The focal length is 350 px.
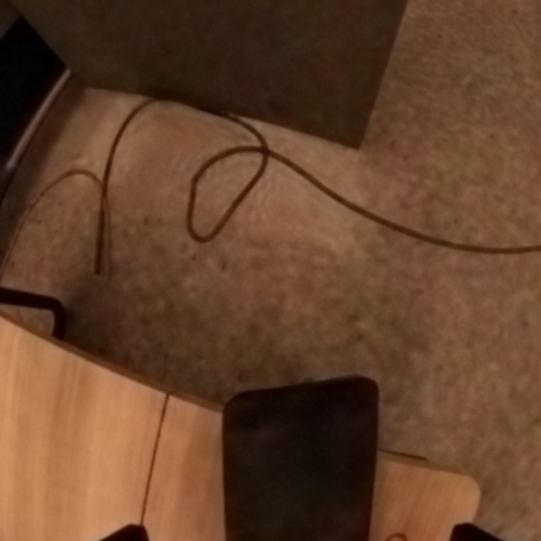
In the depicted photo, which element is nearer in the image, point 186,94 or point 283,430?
point 283,430

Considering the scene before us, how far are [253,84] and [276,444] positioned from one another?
447mm

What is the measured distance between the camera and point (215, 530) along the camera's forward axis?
0.113m

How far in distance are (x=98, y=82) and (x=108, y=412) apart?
0.630 meters

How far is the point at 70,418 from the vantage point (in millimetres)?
126

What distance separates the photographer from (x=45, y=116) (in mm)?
718

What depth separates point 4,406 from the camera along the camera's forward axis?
0.130m

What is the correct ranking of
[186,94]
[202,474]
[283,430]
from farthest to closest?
[186,94], [202,474], [283,430]

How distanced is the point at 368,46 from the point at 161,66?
0.301 m

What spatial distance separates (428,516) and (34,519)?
192mm

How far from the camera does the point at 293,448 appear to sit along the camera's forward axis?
95 millimetres

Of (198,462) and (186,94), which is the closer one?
(198,462)

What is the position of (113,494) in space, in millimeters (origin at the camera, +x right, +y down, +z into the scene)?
(-71, 94, 119)

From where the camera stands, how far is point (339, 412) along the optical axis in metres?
0.097

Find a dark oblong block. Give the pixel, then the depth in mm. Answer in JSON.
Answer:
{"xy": [314, 506], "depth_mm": 91}

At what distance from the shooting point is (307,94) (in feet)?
1.338

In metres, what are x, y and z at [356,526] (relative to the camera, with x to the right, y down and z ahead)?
(0.027, 0.082, 0.088)

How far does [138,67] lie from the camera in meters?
0.454
